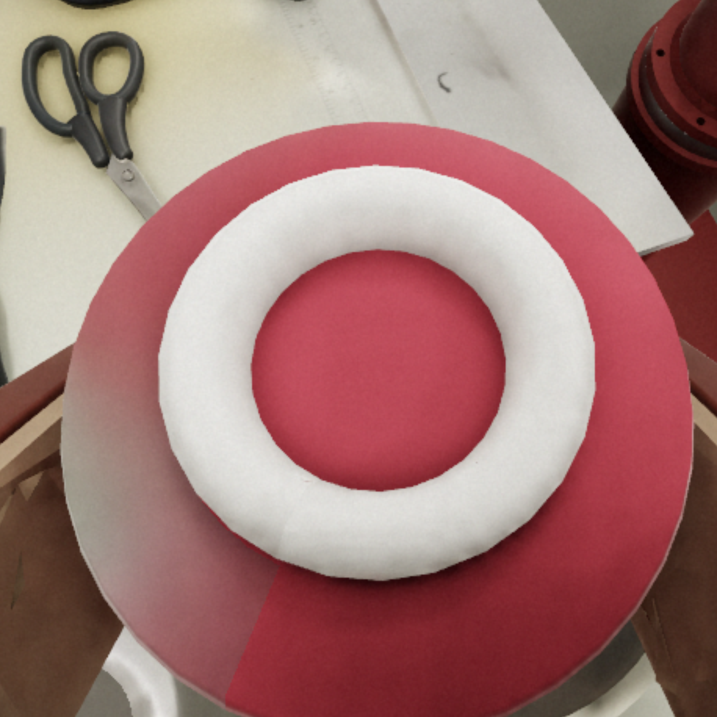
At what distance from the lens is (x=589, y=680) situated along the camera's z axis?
0.158m

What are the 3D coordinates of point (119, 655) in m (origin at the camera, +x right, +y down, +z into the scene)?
(-0.064, 0.080, 0.163)

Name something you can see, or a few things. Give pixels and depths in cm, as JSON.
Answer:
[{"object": "black handled scissors", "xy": [146, 205], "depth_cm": 34.4}]

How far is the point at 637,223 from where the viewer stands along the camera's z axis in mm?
407

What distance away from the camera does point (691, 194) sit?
1.589ft

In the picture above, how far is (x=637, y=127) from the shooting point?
46.3 cm

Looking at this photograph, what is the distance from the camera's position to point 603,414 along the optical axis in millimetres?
32

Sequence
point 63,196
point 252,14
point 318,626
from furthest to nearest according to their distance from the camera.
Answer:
point 252,14
point 63,196
point 318,626

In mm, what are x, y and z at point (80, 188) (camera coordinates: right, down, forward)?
(-160, -98, 356)

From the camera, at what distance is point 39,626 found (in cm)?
4.2

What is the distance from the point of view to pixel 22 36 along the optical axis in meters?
0.382

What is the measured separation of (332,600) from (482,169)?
2.8cm

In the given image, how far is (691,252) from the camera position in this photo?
899 millimetres

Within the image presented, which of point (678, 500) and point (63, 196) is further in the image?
point (63, 196)

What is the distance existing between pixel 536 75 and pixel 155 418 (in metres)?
0.489

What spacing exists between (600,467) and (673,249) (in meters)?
1.012

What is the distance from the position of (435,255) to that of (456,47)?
472mm
